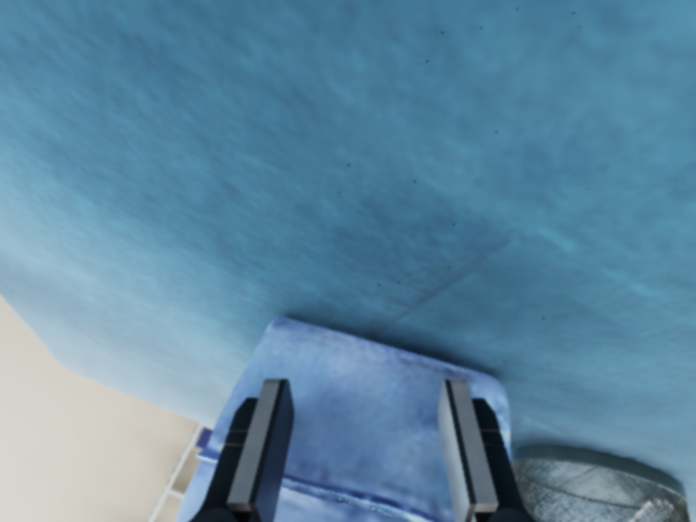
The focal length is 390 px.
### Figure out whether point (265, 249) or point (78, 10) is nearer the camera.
point (78, 10)

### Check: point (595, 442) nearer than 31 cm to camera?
yes

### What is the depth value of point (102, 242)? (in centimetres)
16.9

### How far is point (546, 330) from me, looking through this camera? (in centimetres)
11.7

